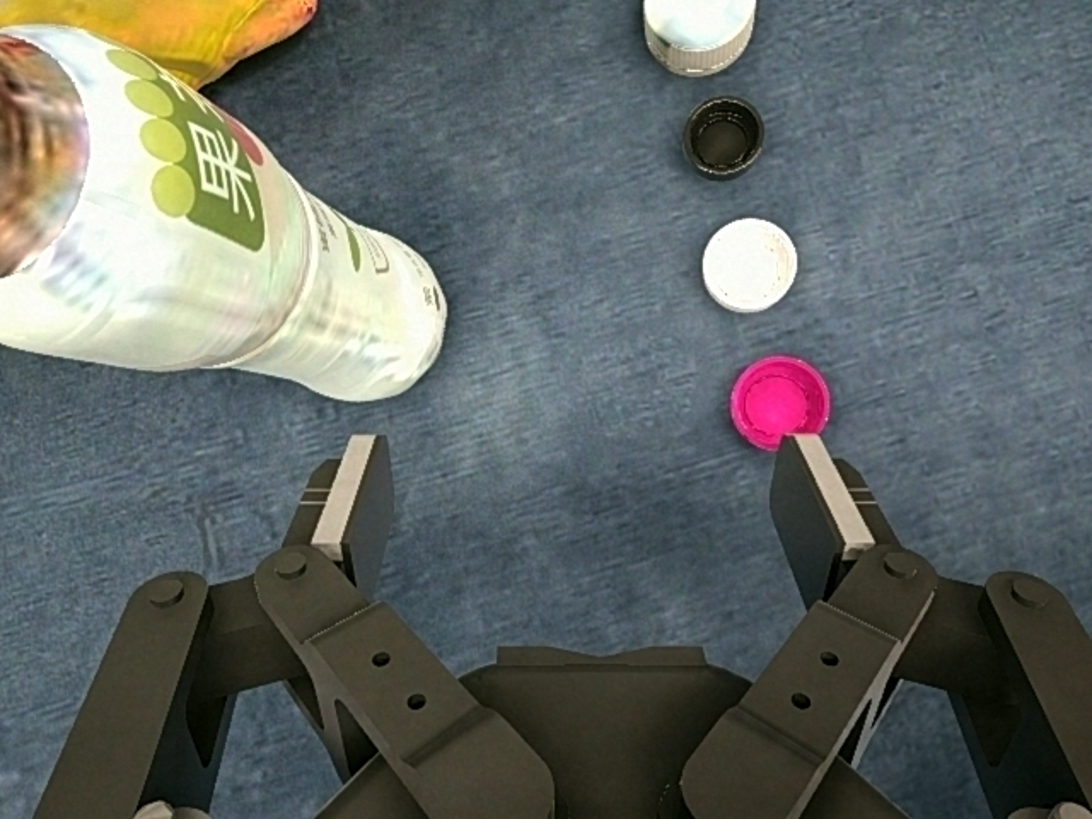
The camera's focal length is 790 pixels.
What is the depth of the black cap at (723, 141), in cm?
28.8
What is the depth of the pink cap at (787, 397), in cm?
26.9
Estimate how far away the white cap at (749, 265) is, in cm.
28.6
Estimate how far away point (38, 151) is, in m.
0.13
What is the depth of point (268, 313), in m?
0.18
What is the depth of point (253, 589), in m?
0.13
